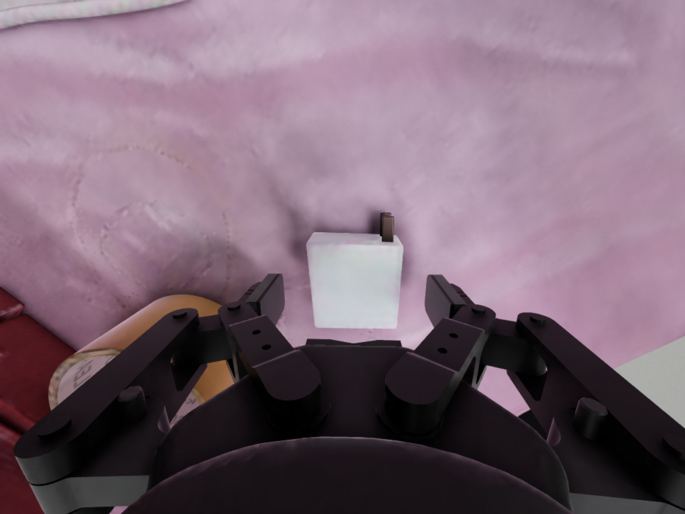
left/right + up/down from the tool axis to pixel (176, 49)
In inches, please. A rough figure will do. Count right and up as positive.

[-4, +5]

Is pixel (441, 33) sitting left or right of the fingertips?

right

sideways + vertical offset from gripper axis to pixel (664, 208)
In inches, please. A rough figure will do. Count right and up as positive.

[+7, +2]

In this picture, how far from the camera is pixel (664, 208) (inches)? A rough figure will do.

6

